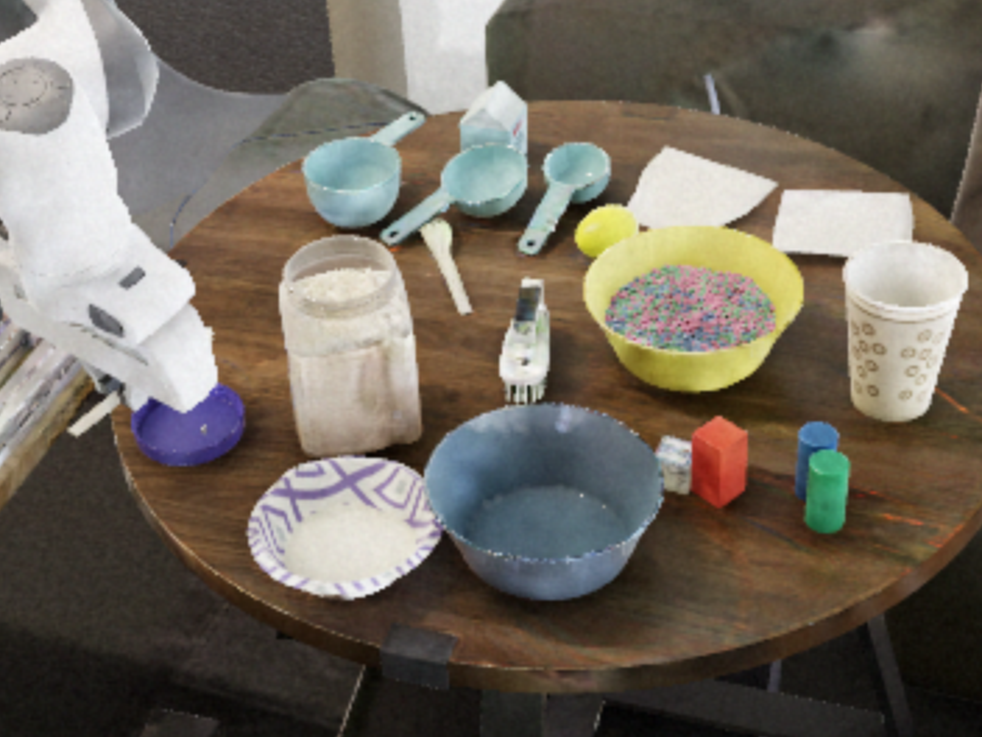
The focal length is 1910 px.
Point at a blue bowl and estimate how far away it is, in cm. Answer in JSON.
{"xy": [562, 478], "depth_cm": 148.8}
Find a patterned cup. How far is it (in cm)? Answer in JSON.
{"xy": [896, 386], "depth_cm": 148.2}
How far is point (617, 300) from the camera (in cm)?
162.2
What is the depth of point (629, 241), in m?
1.631
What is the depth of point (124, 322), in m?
1.320
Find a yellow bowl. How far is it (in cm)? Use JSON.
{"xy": [623, 266], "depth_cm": 163.1}
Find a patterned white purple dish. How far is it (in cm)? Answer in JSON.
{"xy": [316, 506], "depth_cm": 150.0}
